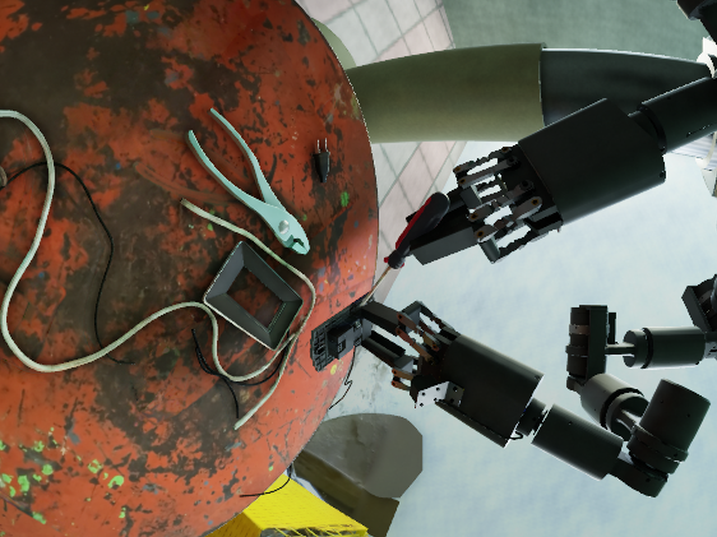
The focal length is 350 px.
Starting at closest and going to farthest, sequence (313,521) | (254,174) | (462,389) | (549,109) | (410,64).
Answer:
(462,389) < (254,174) < (549,109) < (410,64) < (313,521)

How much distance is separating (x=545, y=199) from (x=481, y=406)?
200 millimetres

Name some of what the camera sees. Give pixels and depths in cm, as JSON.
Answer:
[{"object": "long cream cord", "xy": [51, 170], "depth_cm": 18.8}, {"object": "slip joint pliers", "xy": [287, 230], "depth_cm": 37.9}]

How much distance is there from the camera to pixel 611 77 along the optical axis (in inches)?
11.89

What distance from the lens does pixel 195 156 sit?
0.291 metres

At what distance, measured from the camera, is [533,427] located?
27.6cm

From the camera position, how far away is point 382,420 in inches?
56.70

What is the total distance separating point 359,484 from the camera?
51.15 inches

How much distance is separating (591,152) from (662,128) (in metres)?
0.070

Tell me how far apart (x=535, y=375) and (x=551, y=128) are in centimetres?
21.6

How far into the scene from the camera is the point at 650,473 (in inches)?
7.47

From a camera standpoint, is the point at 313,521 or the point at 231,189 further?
the point at 313,521

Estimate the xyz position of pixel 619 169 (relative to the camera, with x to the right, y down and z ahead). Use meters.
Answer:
(0.178, -0.072, 0.188)

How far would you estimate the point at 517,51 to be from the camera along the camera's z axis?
373 mm

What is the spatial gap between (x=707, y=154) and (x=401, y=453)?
1418mm

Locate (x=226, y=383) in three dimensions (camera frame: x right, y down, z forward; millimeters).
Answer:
(-148, 125, 357)

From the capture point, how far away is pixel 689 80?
0.775 feet

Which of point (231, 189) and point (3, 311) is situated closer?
point (3, 311)
